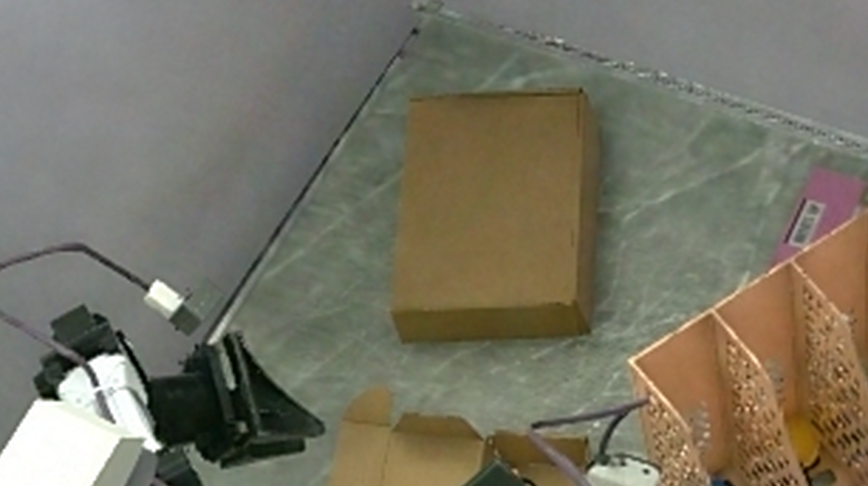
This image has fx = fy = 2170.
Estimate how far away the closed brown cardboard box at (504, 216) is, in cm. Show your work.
Real size ≈ 19.8 cm
Opposite edges: (398, 212), (595, 220)
Size in pixels = √((595 - 398)² + (220 - 212)²) = 197 px
Distance = focal length × real size / size in pixels = 2170 × 19.8 / 197 = 218.1 cm
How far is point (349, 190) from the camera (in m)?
2.298
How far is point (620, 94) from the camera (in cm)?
228.8
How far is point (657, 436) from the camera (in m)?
1.879
